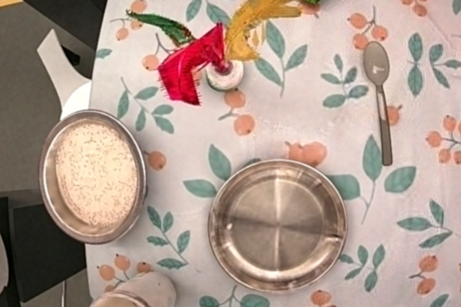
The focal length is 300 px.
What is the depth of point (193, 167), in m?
0.30
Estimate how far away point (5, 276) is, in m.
0.26
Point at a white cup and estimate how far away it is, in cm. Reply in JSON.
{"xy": [153, 285], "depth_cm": 25.2}
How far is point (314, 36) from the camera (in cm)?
31.5
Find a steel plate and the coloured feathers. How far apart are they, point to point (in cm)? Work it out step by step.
Steel plate: at (290, 231), depth ~ 29.5 cm
Coloured feathers: at (228, 62), depth ~ 27.7 cm
Difference across the image ~ 17.7 cm
Depth difference = 29.5 - 27.7 = 1.8 cm
Distance = sqrt(difference across the image**2 + depth difference**2) = sqrt(17.7**2 + 1.8**2) = 17.8 cm
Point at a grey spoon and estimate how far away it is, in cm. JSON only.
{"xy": [377, 57], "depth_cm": 31.2}
